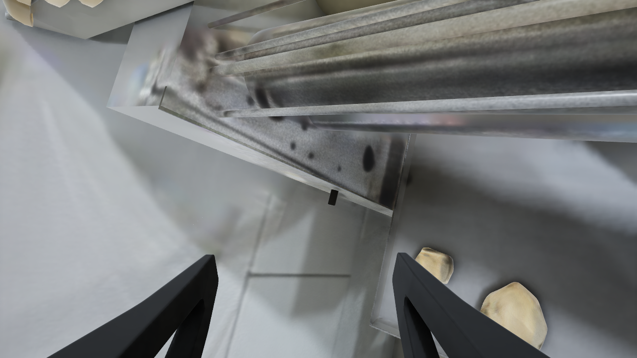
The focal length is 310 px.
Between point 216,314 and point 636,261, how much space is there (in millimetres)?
495

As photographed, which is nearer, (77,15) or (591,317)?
(77,15)

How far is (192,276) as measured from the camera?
92mm

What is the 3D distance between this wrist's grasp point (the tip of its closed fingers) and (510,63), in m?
0.112

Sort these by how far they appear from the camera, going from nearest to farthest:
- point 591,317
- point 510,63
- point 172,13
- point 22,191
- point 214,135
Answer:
point 510,63 < point 172,13 < point 214,135 < point 22,191 < point 591,317

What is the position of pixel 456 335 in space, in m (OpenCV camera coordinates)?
(0.030, 0.034, 0.068)

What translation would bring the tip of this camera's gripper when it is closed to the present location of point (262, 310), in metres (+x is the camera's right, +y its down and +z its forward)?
(-0.086, 0.181, 0.393)

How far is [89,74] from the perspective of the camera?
0.286 m

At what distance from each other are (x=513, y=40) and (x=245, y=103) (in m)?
0.162

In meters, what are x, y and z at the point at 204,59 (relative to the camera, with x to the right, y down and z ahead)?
(-0.070, -0.073, 0.193)

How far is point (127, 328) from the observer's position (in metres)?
0.068

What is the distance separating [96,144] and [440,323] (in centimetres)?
33.1

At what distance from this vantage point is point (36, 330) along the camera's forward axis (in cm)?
27.2

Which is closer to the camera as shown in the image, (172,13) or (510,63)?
(510,63)

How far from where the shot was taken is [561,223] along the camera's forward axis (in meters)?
0.371

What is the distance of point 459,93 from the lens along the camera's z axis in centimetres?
14.3

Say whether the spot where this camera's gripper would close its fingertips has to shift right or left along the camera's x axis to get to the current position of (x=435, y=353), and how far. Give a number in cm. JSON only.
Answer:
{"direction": "right", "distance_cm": 3.9}

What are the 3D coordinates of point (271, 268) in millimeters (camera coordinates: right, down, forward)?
(-76, 147, 516)

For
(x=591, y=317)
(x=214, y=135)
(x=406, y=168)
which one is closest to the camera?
(x=214, y=135)

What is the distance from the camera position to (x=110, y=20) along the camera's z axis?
0.712 feet

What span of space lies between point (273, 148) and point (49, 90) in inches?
7.76

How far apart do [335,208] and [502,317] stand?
35.8cm

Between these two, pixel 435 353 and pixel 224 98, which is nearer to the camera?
pixel 435 353

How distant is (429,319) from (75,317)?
348 millimetres

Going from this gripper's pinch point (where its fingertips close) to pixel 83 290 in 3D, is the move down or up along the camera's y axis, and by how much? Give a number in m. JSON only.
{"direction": "down", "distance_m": 0.075}

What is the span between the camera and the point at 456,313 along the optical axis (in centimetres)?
7.2

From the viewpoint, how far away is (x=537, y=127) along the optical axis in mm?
183
